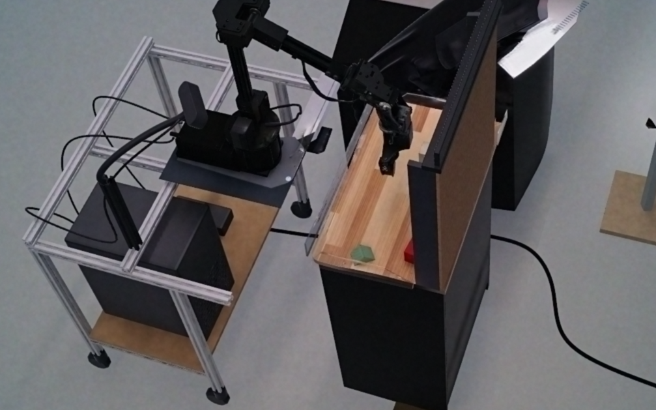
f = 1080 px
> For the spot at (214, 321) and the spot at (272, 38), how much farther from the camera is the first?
About 0.57 metres
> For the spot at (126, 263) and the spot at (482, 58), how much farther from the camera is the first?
About 0.28 metres
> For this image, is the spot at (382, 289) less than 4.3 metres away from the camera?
Yes
